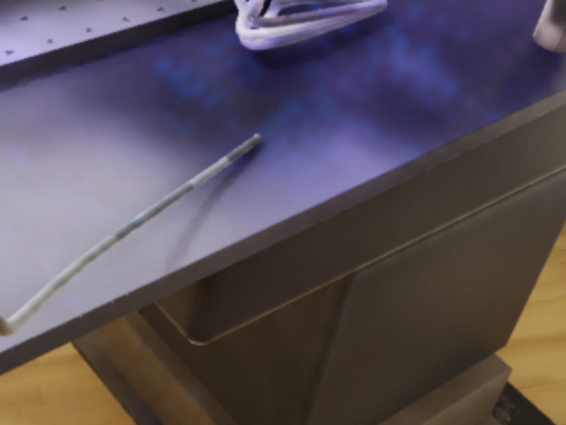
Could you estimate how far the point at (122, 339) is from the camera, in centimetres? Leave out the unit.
120.9
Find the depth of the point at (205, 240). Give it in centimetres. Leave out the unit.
48.6
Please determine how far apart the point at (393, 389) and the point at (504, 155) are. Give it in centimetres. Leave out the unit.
38.6
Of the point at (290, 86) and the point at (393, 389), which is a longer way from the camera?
point at (393, 389)
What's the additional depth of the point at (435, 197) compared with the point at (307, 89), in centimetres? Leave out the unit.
16.5
